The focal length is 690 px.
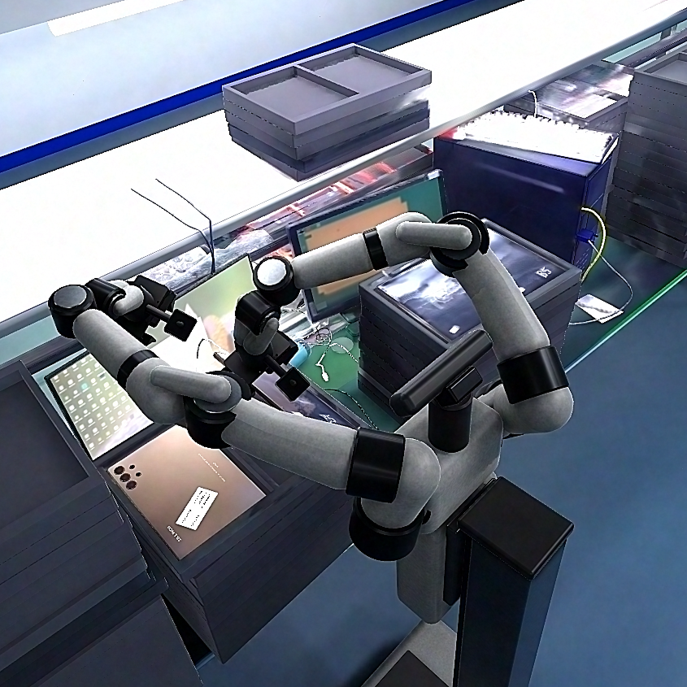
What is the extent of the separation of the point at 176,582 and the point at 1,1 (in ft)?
3.086

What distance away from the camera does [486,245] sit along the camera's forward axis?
1.001 metres

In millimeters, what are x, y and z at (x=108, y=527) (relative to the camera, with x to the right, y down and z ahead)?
(-310, 242, 912)

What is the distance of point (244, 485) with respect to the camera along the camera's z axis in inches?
47.21

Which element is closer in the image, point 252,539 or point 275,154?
point 252,539

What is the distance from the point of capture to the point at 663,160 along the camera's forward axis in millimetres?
2001

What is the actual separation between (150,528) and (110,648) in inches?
7.12

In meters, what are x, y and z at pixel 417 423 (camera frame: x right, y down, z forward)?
(0.110, 0.118, 1.023)

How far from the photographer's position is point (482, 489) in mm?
1066

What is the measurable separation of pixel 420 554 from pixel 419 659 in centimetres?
96.0

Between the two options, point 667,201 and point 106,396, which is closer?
point 106,396

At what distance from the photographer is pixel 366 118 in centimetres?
158.9

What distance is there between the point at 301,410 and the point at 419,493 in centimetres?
40.2

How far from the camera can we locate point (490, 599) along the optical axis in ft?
3.484

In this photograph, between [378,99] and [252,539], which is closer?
[252,539]

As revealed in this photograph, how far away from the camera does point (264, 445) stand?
0.868 meters

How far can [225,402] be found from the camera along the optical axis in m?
0.887

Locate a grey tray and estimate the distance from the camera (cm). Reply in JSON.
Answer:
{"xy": [364, 73], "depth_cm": 171.3}
